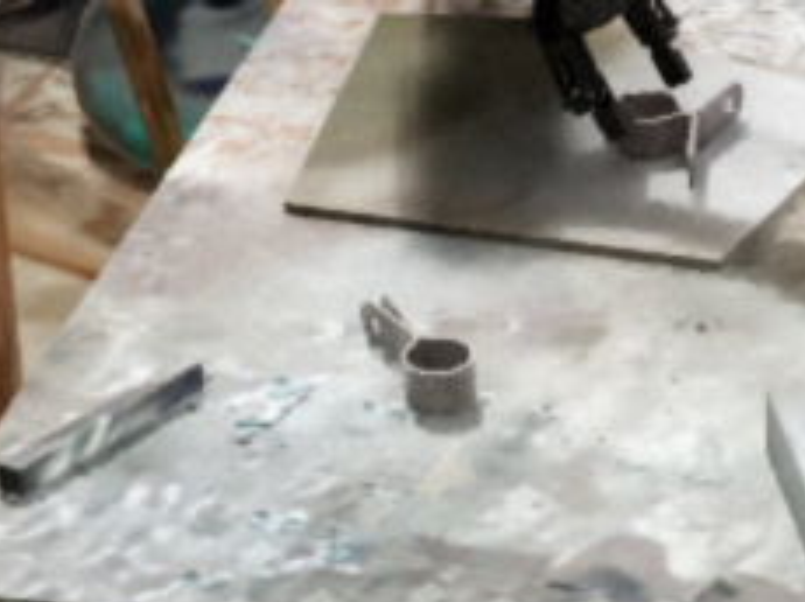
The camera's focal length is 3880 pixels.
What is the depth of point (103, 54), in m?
3.746
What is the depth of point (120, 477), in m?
1.920
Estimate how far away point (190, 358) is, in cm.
200.7
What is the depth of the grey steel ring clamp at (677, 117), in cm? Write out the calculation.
Physical size ≈ 5.4 cm
Endpoints: (628, 94), (717, 136)
Apparent size = sqrt((717 - 628)^2 + (136 - 94)^2) = 98 px
Distance from the camera = focal length * physical size / apparent size = 3880 * 5.4 / 98 = 213.8 cm
